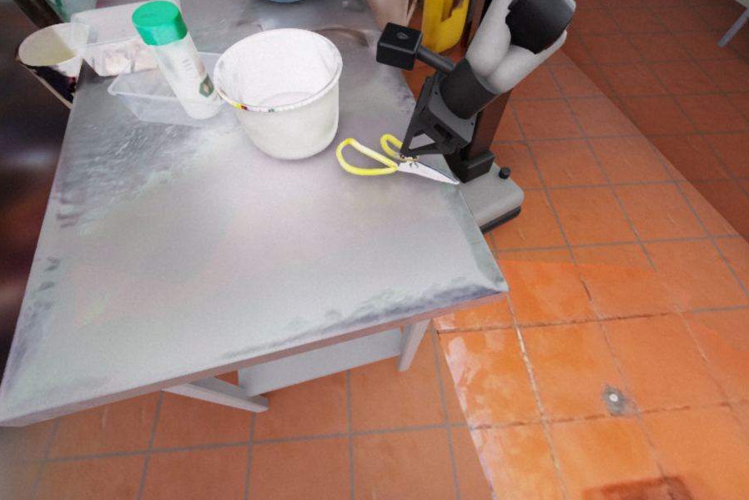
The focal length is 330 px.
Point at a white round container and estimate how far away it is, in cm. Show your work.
Position in the image: (266, 59)
Edges: (271, 155), (280, 29)
Span in pixels = √((280 - 271)² + (155 - 29)²) = 126 px
True span ≈ 19.4 cm
Depth = focal length · true span / span in pixels = 330 · 19.4 / 126 = 50.8 cm
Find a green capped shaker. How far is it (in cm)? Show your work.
Position in the image: (180, 59)
Edges: (167, 80), (203, 62)
Span in pixels = √((203 - 167)² + (80 - 62)²) = 40 px
True span ≈ 6.0 cm
Depth = focal length · true span / span in pixels = 330 · 6.0 / 40 = 49.5 cm
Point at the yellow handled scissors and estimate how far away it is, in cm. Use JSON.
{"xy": [432, 174], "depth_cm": 48.6}
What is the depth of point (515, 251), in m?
1.337
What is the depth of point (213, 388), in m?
0.701
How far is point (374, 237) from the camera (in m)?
0.469
